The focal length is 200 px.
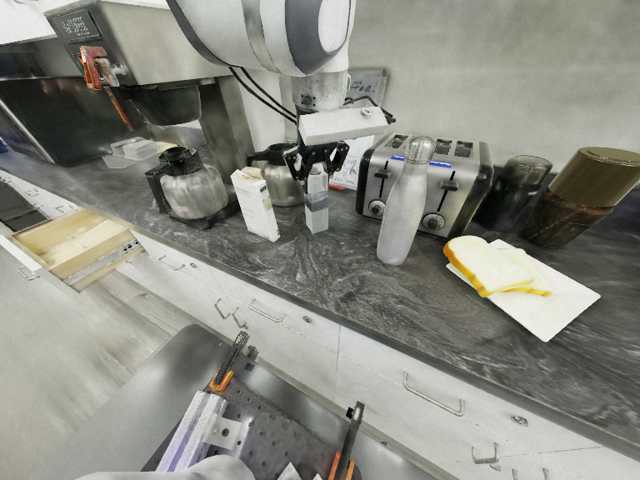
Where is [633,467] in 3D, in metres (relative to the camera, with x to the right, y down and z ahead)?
(0.436, 0.317, 0.284)

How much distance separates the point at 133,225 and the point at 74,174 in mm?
682

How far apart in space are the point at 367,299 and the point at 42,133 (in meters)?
1.55

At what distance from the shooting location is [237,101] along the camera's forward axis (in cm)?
56.9

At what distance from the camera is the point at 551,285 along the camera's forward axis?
1.336 ft

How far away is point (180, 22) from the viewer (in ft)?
0.72

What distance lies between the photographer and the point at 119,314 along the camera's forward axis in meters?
1.35

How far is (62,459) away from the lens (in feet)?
1.11

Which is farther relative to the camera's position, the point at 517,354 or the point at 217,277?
the point at 217,277

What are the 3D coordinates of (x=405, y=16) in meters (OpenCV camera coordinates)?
(0.221, -0.578, 0.529)

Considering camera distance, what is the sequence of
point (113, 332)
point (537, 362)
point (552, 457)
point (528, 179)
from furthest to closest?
point (113, 332), point (528, 179), point (552, 457), point (537, 362)

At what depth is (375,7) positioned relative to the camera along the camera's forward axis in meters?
0.54

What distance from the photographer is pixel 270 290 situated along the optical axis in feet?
1.50

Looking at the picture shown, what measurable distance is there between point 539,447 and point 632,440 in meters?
0.17

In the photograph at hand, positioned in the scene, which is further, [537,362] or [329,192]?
[329,192]

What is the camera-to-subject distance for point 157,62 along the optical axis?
15.43 inches

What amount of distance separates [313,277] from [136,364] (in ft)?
4.40

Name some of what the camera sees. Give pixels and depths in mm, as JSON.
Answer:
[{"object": "cupboard door", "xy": [362, 386], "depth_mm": 591}, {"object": "silver coffee pot", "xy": [181, 183], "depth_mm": 549}, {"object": "white carton box", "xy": [254, 197], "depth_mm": 464}, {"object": "gray rectangular container", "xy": [318, 217], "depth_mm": 506}, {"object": "white plate", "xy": [567, 293], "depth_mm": 390}, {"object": "silver metal bottle", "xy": [397, 225], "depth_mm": 390}]
